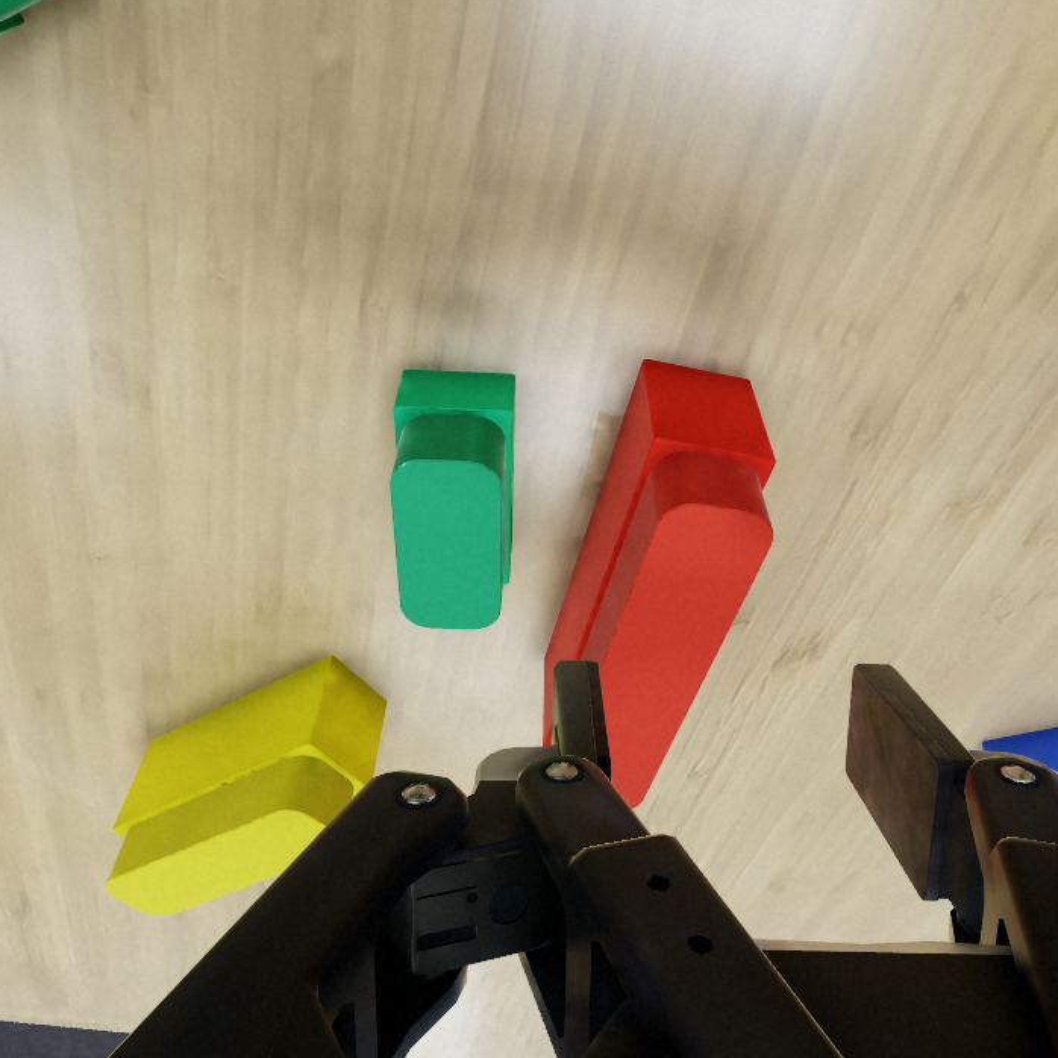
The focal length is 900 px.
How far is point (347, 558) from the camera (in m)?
0.292
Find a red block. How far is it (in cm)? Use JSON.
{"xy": [646, 566], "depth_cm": 21.3}
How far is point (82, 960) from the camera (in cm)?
46.6
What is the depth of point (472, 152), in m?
0.212
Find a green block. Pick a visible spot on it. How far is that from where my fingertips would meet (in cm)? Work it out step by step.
Where the fingertips would meet: pixel (722, 712), depth: about 16.5 cm
Green block: pixel (447, 470), depth: about 22.0 cm
Forward = object depth - fingertip depth = 22.0 - 16.5 = 5.5 cm
Right of the fingertips: about -5.7 cm
Down from the fingertips: about -4.5 cm
Distance = sqrt(forward^2 + right^2 + down^2) = sqrt(5.5^2 + (-5.7)^2 + (-4.5)^2) = 9.1 cm
